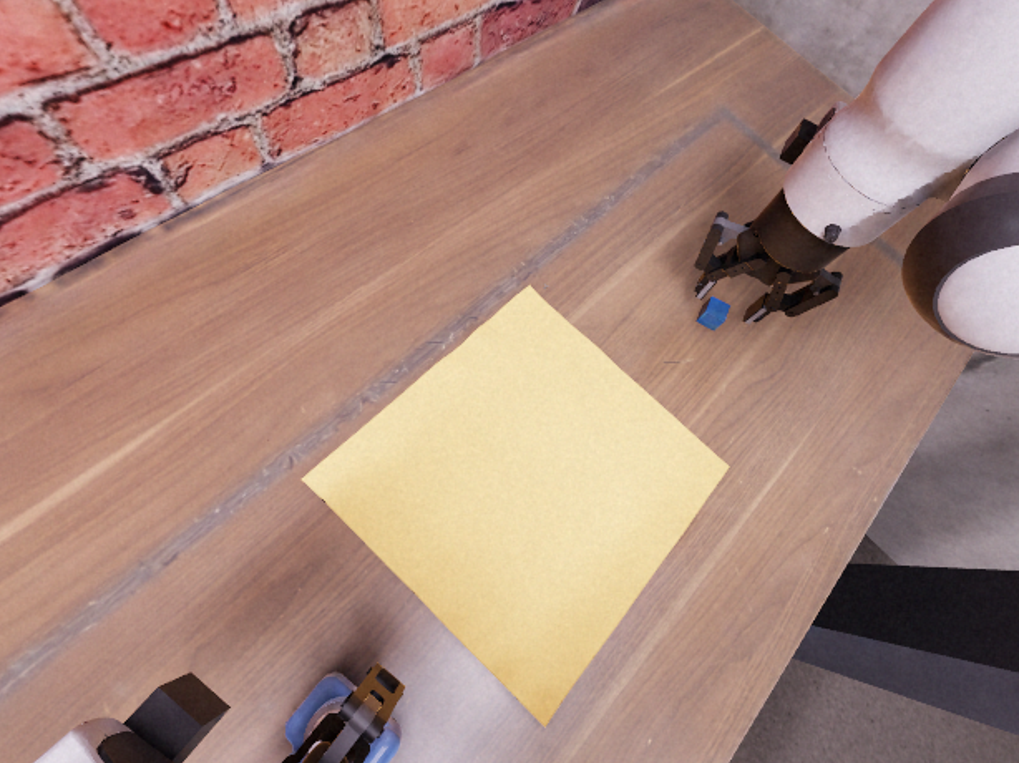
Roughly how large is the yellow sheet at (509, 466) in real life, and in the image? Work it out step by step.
Physical span ≈ 30.1 cm
Edges: (421, 376), (637, 597)
Span in pixels = √((637 − 421)² + (597 − 376)²) = 309 px
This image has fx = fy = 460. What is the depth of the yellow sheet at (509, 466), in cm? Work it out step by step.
Depth = focal length × physical span / span in pixels = 460 × 30.1 / 309 = 44.8 cm
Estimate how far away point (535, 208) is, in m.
0.571
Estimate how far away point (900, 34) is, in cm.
68.2
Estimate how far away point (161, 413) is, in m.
0.418
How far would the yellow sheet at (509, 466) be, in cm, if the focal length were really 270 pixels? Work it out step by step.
Depth = focal length × physical span / span in pixels = 270 × 30.1 / 309 = 26.3 cm
